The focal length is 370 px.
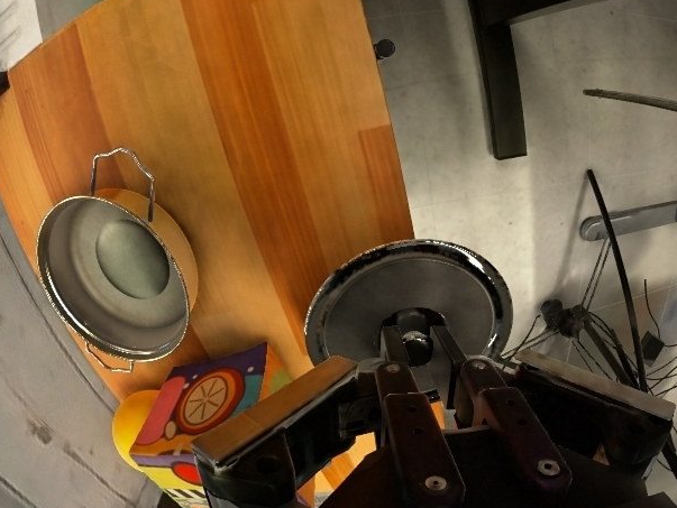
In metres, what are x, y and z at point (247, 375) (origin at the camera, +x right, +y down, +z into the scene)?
(-0.048, 0.064, 0.185)

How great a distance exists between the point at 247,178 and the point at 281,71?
0.052 m

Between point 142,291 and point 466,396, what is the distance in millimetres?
182

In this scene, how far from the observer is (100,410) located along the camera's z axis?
22.7 cm

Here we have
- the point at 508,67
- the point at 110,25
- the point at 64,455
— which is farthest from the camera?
the point at 508,67

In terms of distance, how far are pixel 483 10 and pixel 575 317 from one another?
27.19 inches

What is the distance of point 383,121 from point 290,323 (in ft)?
0.390

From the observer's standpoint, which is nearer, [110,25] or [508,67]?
[110,25]

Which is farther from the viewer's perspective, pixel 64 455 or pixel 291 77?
pixel 64 455

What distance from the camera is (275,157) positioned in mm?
163

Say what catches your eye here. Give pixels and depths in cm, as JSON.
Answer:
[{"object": "small silver pan", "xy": [104, 280], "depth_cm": 19.6}, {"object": "light stand", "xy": [577, 316], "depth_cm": 72.7}]

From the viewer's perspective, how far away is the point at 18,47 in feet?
0.435

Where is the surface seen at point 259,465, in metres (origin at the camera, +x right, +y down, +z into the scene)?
(-0.018, 0.048, 0.073)

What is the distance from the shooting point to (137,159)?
5.48 inches

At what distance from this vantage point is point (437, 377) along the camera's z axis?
14.5 centimetres

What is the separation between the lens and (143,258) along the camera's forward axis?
0.616 feet

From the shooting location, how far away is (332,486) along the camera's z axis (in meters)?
0.289

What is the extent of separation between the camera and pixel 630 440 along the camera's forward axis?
0.066 metres
